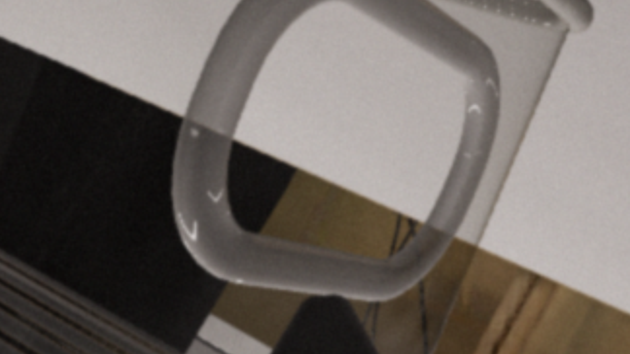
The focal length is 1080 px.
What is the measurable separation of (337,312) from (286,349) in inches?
0.42

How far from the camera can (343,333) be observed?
0.100 metres

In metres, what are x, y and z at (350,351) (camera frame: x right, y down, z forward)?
(0.003, 0.015, 0.096)

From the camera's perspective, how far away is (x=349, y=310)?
0.351ft

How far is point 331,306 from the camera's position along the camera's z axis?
10.8 cm

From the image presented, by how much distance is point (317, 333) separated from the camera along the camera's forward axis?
0.100 metres

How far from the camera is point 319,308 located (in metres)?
0.107

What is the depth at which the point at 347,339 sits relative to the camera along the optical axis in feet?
0.323

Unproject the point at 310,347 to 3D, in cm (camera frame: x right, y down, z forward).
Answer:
(0.0, 1.5, 9.7)

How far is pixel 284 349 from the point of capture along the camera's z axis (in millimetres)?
97

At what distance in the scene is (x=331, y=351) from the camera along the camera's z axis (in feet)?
0.314

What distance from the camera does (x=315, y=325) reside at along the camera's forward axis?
102 mm

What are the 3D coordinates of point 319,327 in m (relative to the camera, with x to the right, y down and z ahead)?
(0.000, 0.014, 0.102)
